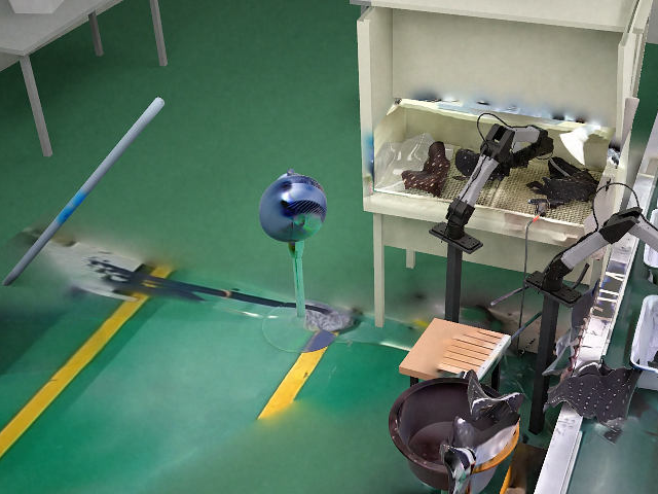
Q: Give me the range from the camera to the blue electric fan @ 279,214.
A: 3.80 meters
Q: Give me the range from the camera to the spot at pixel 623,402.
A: 2.99 meters
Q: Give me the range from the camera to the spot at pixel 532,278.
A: 3.44 meters
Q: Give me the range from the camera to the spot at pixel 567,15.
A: 3.39 meters
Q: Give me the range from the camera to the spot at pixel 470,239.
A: 3.65 meters
